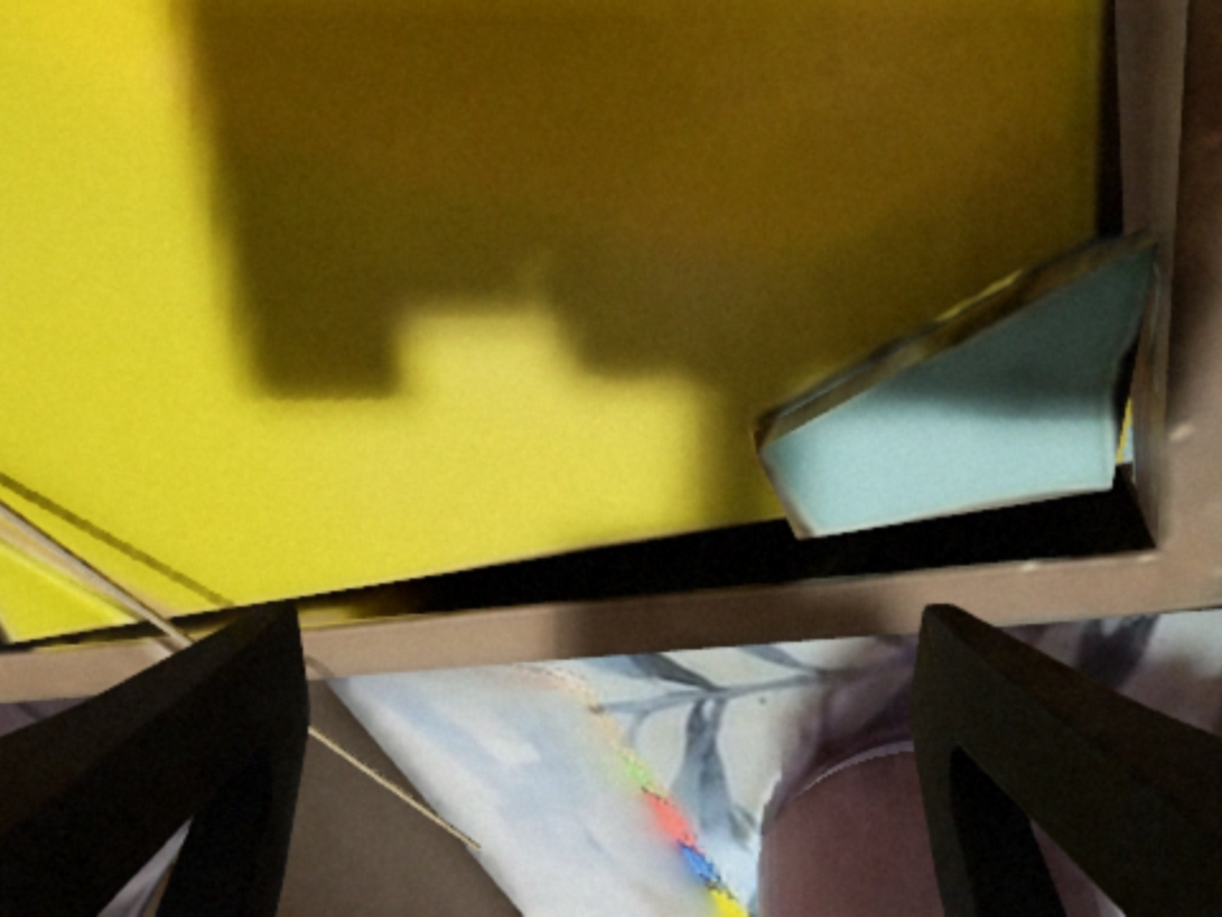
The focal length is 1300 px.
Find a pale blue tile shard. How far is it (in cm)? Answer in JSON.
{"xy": [925, 413], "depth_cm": 16.6}
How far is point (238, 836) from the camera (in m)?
0.113
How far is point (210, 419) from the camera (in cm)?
17.0
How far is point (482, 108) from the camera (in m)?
0.147
